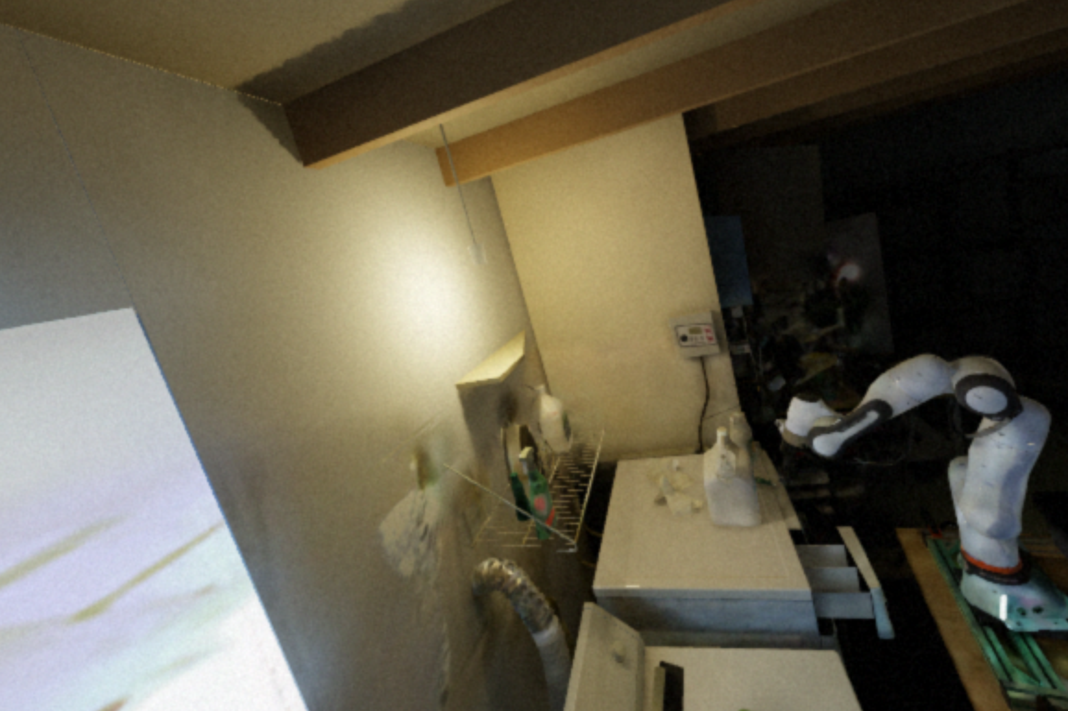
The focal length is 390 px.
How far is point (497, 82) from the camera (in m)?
0.750
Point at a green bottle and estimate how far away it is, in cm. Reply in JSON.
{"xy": [540, 490], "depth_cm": 114.2}
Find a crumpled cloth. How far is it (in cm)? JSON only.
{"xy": [680, 501], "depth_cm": 146.3}
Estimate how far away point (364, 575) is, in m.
0.832
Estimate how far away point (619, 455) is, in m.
2.004
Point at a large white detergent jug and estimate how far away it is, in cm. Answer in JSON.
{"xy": [732, 495], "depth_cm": 132.7}
